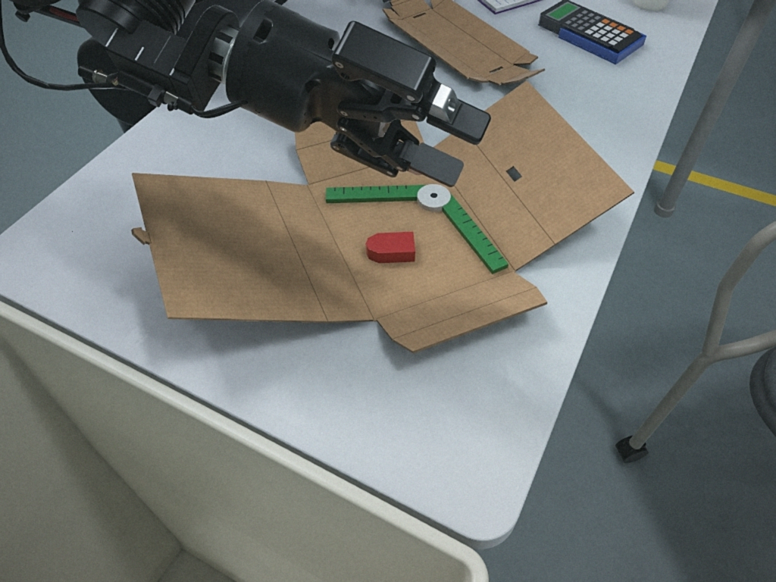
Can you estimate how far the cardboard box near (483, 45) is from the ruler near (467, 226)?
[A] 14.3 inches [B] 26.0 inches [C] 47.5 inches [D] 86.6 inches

[A]

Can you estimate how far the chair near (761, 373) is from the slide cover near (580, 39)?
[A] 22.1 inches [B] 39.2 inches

[A]

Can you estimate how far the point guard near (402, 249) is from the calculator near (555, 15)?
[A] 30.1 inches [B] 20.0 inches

[B]

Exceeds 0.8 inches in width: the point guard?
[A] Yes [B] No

[A]

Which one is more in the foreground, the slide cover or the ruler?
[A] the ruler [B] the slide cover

[A]

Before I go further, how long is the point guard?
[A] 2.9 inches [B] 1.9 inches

[B]

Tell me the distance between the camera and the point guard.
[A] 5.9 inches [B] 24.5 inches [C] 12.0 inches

[B]

